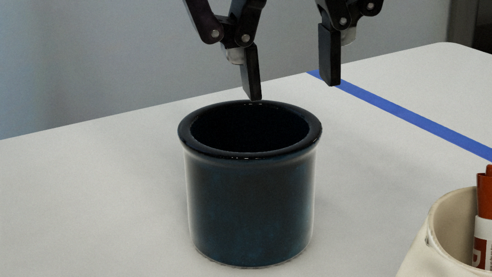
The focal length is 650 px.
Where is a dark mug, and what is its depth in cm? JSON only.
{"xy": [245, 143], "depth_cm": 52.1}
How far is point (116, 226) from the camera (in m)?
0.52
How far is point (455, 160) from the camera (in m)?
0.62
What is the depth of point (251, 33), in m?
0.39
